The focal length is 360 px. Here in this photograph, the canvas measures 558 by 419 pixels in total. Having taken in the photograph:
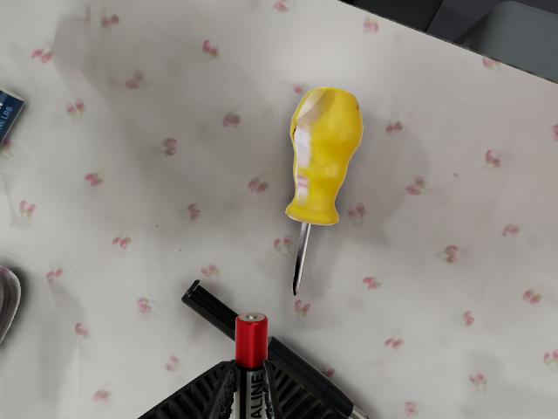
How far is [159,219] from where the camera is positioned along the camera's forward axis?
186 mm

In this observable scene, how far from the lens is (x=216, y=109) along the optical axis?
0.602ft

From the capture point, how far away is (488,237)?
18.7 centimetres

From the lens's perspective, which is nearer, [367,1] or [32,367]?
[32,367]

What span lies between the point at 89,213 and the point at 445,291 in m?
0.192

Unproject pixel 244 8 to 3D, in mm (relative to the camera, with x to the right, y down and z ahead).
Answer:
(-17, -102, 181)

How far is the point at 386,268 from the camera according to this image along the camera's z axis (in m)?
0.188

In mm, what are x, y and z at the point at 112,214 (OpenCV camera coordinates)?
(-87, 3, 186)

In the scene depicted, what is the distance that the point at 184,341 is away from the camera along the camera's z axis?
190 millimetres

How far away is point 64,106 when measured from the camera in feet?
0.601

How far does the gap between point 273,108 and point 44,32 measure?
0.401 feet

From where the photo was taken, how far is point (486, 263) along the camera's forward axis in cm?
18.8

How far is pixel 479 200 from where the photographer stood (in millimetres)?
186

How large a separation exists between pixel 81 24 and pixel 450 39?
4.673ft

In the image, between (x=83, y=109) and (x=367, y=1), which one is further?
(x=367, y=1)

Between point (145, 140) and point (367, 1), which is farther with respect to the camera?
point (367, 1)

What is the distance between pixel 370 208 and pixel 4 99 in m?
0.188
